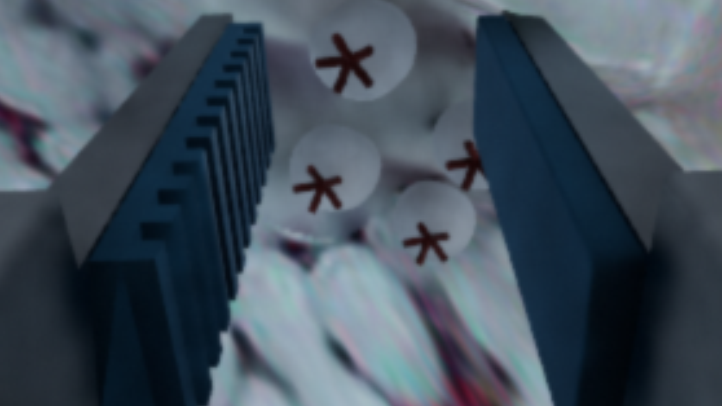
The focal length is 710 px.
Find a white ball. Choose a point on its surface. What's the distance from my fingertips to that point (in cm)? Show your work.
Where the fingertips would meet: pixel (368, 79), depth ~ 8.7 cm
White ball: pixel (350, 166), depth ~ 10.9 cm
Forward = object depth - fingertip depth = 10.9 - 8.7 = 2.2 cm
Right of the fingertips ~ -0.3 cm
Down from the fingertips ~ 1.1 cm
Straight-line distance = sqrt(forward**2 + right**2 + down**2) = sqrt(2.2**2 + (-0.3)**2 + 1.1**2) = 2.5 cm
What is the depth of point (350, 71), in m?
0.093
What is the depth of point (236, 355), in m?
0.123
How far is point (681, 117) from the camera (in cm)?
10.1
